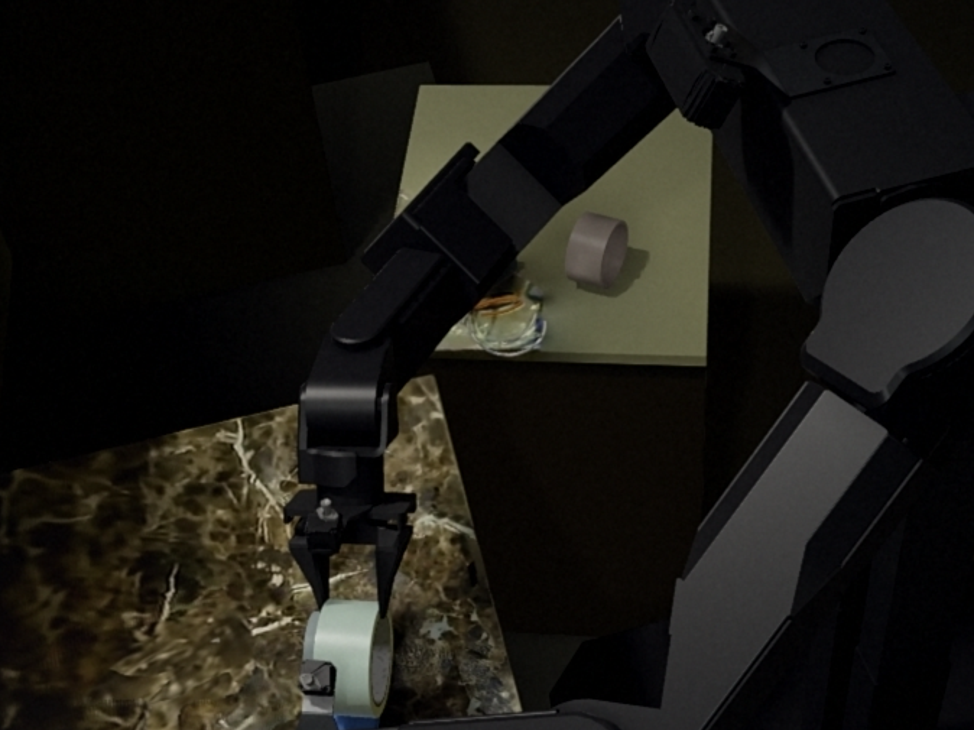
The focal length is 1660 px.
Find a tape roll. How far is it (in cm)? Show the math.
Location: (601, 268)
Edges: (588, 284), (605, 215)
Span in pixels = √((605 - 588)² + (284 - 215)²) = 71 px
Physical span ≈ 8.3 cm
Depth = focal length · physical span / span in pixels = 1660 · 8.3 / 71 = 194.1 cm
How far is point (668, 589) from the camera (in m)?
2.29
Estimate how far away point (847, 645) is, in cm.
174.5
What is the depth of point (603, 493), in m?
2.15
